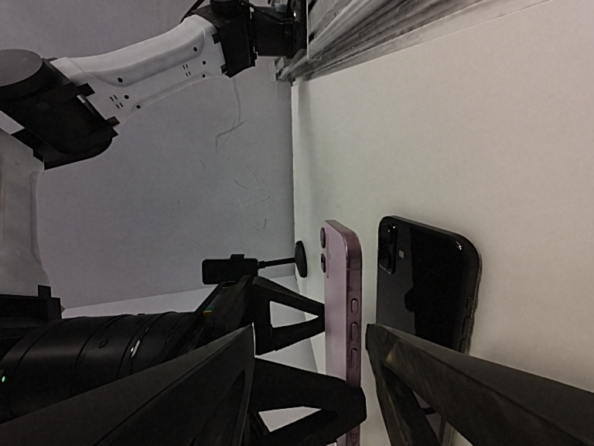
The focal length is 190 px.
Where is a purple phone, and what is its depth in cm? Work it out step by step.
Pixel: (348, 355)
Edges: (340, 223), (345, 380)
Apparent size = sqrt((345 - 340)**2 + (380 - 223)**2) = 157 px
Physical size ~ 8.0 cm
Depth = focal length * physical size / apparent size = 190 * 8.0 / 157 = 9.7 cm
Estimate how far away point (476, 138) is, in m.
0.086
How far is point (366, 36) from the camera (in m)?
0.166
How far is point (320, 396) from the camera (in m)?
0.091
